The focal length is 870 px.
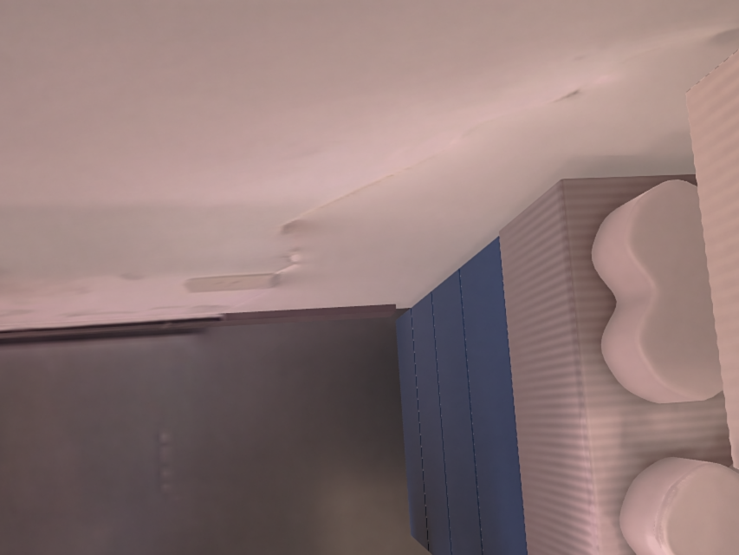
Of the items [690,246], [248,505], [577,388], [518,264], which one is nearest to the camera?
[690,246]

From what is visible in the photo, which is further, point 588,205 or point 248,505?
point 248,505

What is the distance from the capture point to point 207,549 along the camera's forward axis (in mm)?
1180

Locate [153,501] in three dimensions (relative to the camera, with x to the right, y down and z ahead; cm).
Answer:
(-29.1, 30.2, 118.2)

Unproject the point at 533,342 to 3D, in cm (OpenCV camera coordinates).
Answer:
(11.0, 4.4, 58.2)

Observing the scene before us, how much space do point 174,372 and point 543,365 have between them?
75.8cm

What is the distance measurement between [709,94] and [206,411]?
3.217 ft

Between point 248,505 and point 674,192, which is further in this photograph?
point 248,505

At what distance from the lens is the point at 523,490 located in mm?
622

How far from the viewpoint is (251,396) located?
1217 mm

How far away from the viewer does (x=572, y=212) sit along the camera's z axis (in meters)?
0.51

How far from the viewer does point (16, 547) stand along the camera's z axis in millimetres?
1157

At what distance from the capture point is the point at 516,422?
632 mm

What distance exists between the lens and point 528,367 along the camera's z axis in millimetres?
594

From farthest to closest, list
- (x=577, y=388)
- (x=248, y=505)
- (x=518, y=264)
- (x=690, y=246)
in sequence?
1. (x=248, y=505)
2. (x=518, y=264)
3. (x=577, y=388)
4. (x=690, y=246)

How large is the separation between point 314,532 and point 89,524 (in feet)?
0.98

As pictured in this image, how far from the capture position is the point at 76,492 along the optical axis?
1.17 metres

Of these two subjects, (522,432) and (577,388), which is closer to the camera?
(577,388)

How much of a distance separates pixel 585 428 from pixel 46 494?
89.9cm

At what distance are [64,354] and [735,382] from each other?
1042mm

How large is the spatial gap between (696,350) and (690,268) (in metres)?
0.04

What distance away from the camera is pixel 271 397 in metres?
1.22

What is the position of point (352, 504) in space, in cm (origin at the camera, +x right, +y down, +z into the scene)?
(-2.4, 31.4, 120.8)
